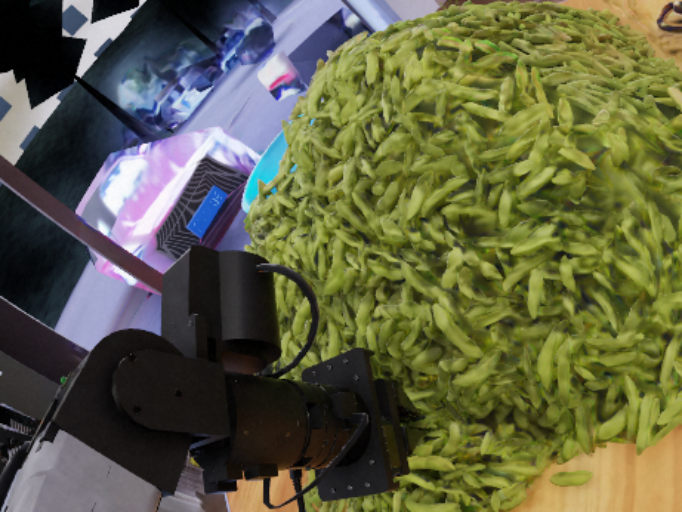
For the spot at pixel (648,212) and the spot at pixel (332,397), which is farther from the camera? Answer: It's the spot at pixel (648,212).
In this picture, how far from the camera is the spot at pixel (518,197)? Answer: Estimated at 14.1 in.
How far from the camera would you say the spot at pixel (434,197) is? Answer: About 15.0 in from the camera.
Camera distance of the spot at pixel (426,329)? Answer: 14.9 in.
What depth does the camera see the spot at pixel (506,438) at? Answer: 14.8 in from the camera.
